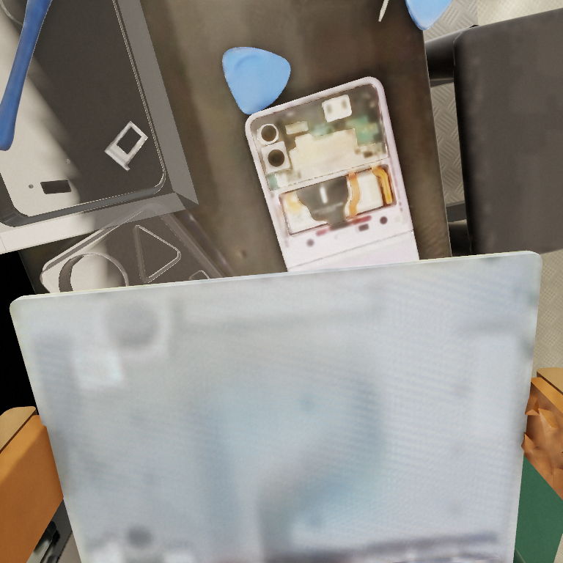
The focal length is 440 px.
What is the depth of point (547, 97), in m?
0.507
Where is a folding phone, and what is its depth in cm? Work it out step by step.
Pixel: (330, 136)
Edge pixels: (264, 195), (400, 166)
Span in the image = sqrt((400 - 264)^2 + (195 - 166)^2) = 139 px
Real span ≈ 7.3 cm
Distance from the camera = focal length * real span / span in the image = 440 * 7.3 / 139 = 23.1 cm
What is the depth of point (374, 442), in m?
0.064
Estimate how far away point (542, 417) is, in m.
0.060
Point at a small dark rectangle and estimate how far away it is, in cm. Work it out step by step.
Pixel: (50, 186)
Edge pixels: (41, 188), (69, 185)
Span in the image = sqrt((69 - 41)^2 + (188 - 185)^2) = 28 px
Real span ≈ 1.5 cm
Distance from the camera = focal length * real span / span in the image = 440 * 1.5 / 28 = 23.6 cm
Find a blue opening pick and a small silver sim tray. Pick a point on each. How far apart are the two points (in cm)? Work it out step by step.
Blue opening pick: pixel (259, 90), depth ≈ 22.6 cm
Small silver sim tray: pixel (121, 157), depth ≈ 23.2 cm
Difference across the image ≈ 7.9 cm
Depth difference = 23.2 - 22.6 = 0.6 cm
Distance = sqrt(difference across the image^2 + depth difference^2) = sqrt(7.9^2 + 0.6^2) = 7.9 cm
